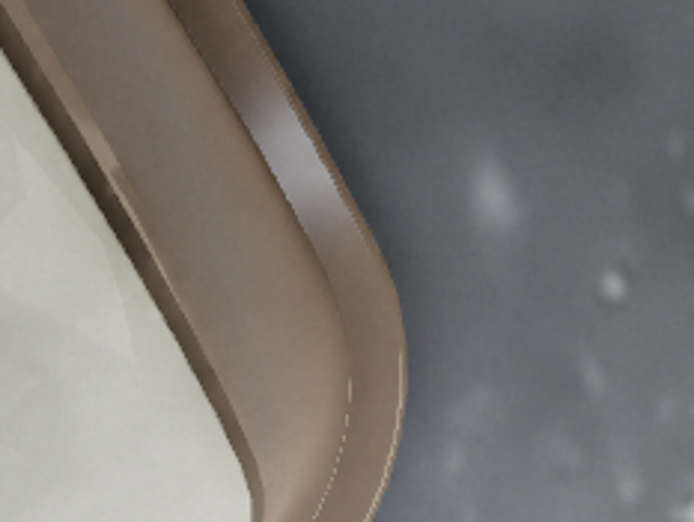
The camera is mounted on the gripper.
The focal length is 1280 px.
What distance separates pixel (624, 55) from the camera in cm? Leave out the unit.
22.6

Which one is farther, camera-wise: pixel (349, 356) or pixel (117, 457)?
pixel (349, 356)

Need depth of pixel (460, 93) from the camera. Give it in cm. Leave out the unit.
21.6

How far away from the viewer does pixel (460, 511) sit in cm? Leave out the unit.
23.1

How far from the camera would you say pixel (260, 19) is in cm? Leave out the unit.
20.0

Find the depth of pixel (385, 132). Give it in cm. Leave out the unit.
21.2

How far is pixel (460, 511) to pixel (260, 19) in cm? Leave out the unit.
9.5

